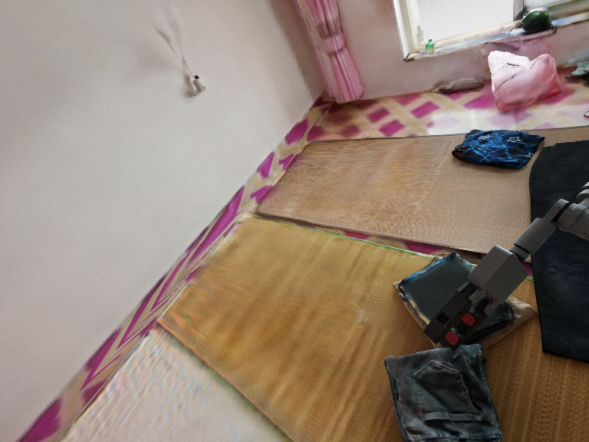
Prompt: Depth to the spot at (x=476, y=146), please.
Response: 1.50 meters.

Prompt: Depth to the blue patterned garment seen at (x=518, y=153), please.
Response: 1.37 meters.

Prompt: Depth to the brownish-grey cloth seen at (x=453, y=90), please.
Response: 1.96 meters.

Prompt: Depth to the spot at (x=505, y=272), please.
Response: 0.77 meters.

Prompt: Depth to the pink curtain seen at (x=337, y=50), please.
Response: 2.12 meters.

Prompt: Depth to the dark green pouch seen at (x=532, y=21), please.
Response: 1.58 meters.

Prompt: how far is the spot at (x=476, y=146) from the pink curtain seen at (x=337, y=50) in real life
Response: 1.20 meters.

